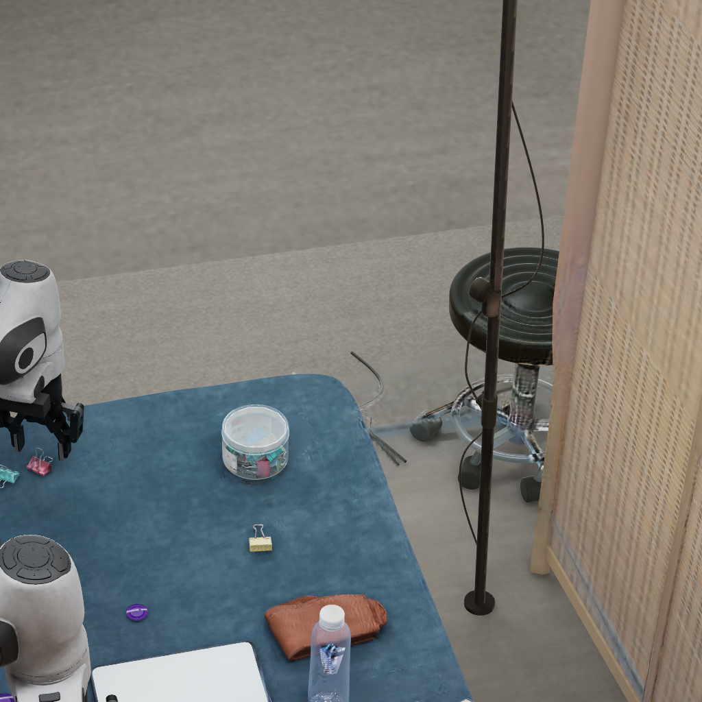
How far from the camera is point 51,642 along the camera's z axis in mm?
2021

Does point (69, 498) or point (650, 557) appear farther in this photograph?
point (650, 557)

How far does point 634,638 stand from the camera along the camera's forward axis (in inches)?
140.71

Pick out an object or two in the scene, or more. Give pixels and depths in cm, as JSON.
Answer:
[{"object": "clear bottle", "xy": [323, 648], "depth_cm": 259.9}]

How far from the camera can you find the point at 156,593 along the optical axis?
9.373 feet

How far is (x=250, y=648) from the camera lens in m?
2.772

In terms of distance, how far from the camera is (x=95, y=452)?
308.3cm

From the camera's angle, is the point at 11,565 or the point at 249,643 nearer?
the point at 11,565

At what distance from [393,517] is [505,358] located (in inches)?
36.94

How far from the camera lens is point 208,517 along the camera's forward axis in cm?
297.9

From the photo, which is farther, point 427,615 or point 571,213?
point 571,213

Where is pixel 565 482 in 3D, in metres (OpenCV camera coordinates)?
(0.399, 0.246, 3.759)

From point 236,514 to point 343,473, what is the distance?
0.607 feet

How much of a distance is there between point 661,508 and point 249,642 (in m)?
0.878

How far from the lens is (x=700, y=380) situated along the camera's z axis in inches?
122.63

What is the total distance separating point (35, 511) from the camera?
298.0 centimetres

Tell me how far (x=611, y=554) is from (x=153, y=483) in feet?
3.168

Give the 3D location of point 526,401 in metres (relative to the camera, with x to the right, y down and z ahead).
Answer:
(0.357, 0.103, 4.113)
